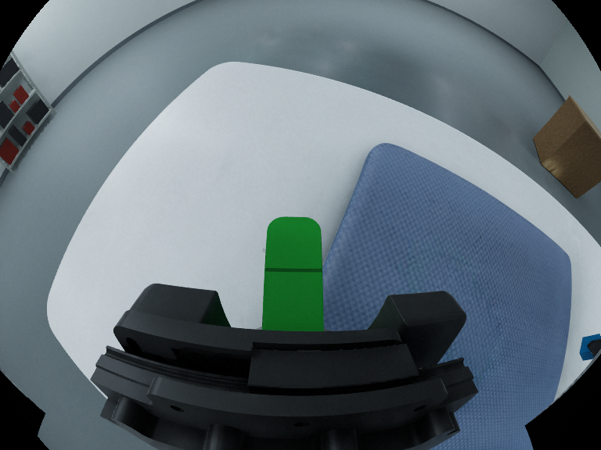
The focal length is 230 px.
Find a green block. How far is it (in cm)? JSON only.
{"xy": [301, 305], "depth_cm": 10.9}
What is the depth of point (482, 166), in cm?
29.8
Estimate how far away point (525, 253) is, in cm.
21.6
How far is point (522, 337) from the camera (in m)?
0.172
